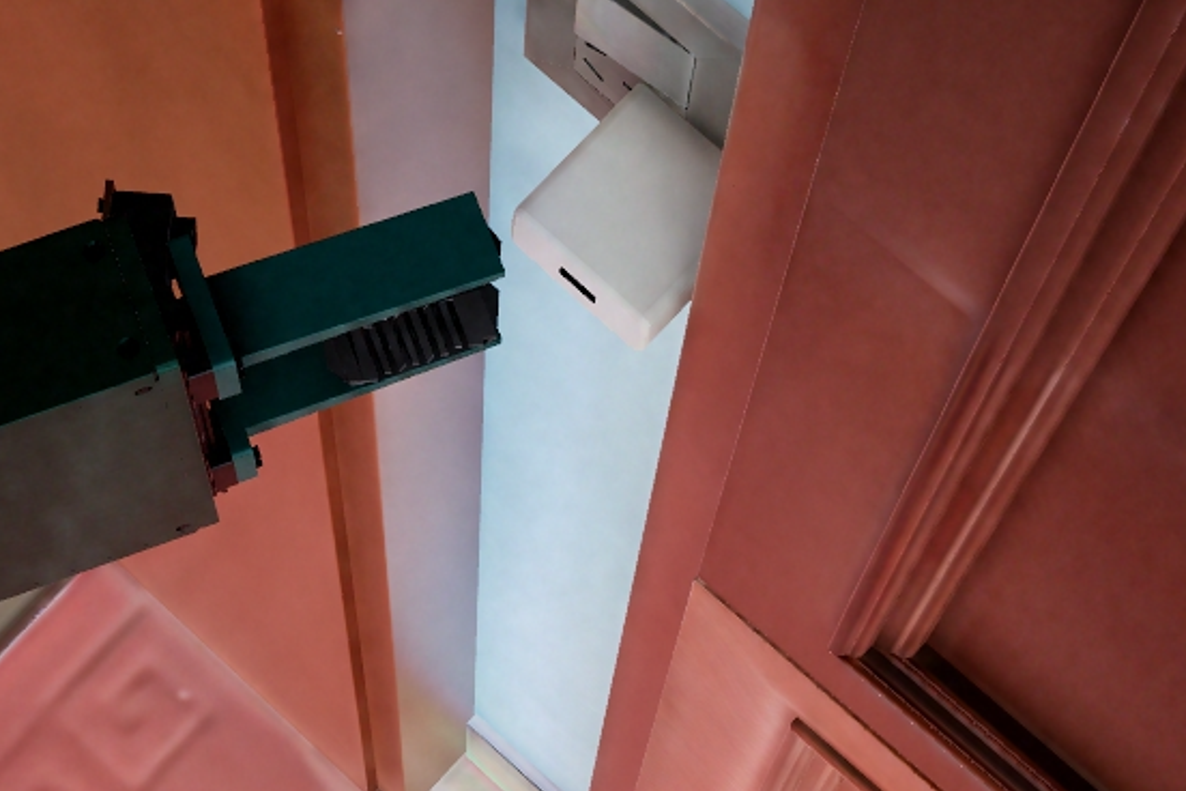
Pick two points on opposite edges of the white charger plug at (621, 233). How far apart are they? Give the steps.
Actual size ≈ 5.7 cm
Edge pixels: (567, 292), (710, 139)
Size in the image = √((710 − 567)² + (292 − 139)²) = 209 px
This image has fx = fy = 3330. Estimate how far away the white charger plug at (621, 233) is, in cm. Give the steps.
Distance = focal length × actual size ÷ size in the image = 3330 × 5.7 ÷ 209 = 90.8 cm
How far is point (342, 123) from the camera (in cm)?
95.1
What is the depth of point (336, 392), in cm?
92.3
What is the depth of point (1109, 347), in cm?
65.0
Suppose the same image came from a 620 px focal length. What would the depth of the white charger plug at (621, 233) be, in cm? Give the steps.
Distance = focal length × actual size ÷ size in the image = 620 × 5.7 ÷ 209 = 16.9 cm
